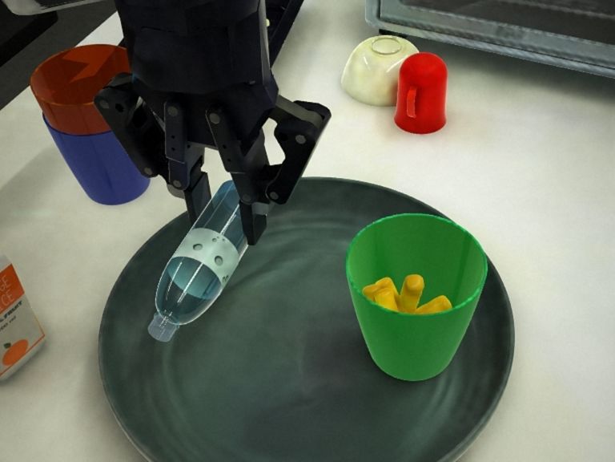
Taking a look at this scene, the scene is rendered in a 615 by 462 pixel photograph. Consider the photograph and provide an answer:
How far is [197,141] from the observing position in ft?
1.409

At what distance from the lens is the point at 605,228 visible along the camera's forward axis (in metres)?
0.555

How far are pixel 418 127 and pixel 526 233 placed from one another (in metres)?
0.141

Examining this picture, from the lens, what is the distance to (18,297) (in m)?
0.461

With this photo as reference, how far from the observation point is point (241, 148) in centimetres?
43.1

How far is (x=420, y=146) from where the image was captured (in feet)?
2.074

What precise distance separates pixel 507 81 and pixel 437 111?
102 mm

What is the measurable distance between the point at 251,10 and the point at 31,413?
0.909 feet

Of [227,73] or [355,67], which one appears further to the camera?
[355,67]

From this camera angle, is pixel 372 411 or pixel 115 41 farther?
pixel 115 41

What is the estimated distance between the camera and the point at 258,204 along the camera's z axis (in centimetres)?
44.9

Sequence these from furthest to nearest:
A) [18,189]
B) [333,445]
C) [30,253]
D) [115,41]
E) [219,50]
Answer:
[115,41]
[18,189]
[30,253]
[333,445]
[219,50]

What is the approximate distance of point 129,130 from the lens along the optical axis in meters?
0.440

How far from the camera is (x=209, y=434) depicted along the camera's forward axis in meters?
0.440

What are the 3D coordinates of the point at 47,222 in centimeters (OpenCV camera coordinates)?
(-20.0, -0.6, 58.5)

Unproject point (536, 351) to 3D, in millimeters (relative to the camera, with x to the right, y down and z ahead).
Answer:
(144, 76, 479)

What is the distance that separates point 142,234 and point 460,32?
1.099ft

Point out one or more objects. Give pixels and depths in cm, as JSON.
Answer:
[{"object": "toy chip", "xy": [407, 293], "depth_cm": 44.1}, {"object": "clear bottle", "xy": [181, 289], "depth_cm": 42.9}]
